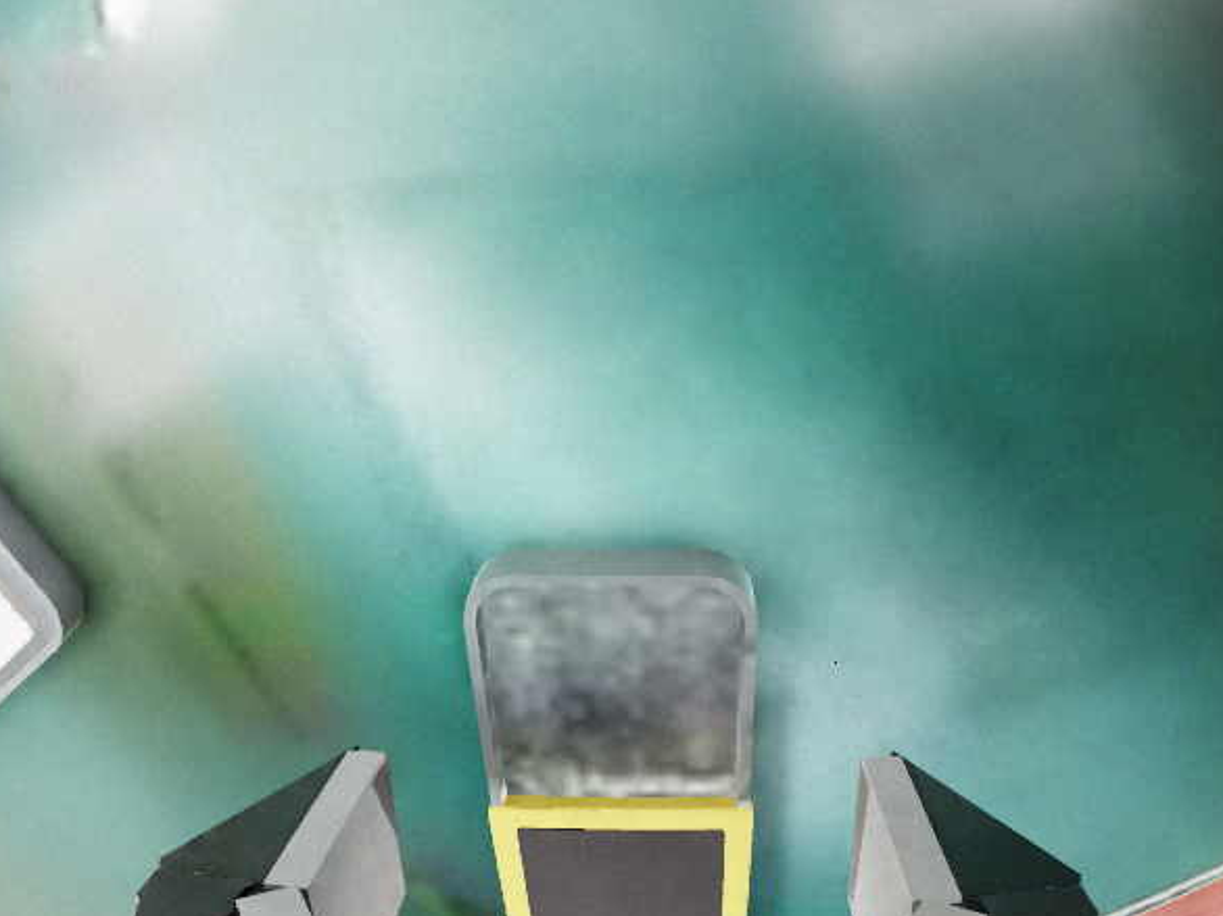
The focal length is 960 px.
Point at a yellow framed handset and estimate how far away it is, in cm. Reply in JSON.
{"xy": [658, 812], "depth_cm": 16.8}
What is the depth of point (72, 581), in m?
0.159
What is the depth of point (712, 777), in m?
0.169
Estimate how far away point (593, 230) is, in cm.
13.9
